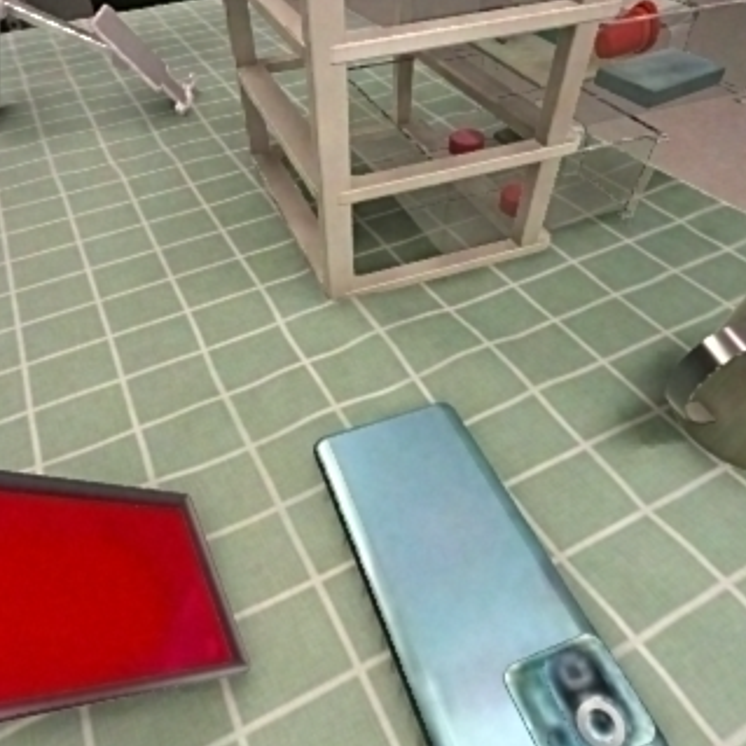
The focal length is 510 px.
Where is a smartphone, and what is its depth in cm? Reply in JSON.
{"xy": [527, 737], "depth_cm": 16.3}
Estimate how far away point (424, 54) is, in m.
0.382
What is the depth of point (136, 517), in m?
0.201
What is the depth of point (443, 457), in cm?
23.0
